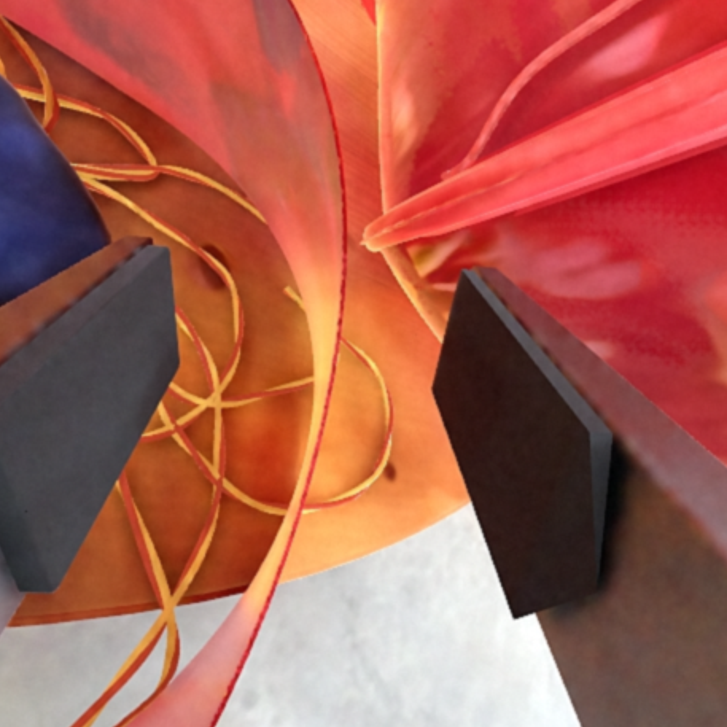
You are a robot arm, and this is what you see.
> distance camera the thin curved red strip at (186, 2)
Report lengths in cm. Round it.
13 centimeters
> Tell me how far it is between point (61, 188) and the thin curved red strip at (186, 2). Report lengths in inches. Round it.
3 inches
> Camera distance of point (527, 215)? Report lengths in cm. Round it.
12 centimeters
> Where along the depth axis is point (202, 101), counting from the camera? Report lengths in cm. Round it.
18 centimeters
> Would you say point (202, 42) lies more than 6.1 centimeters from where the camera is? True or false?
true
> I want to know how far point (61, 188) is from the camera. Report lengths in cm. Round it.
13 centimeters
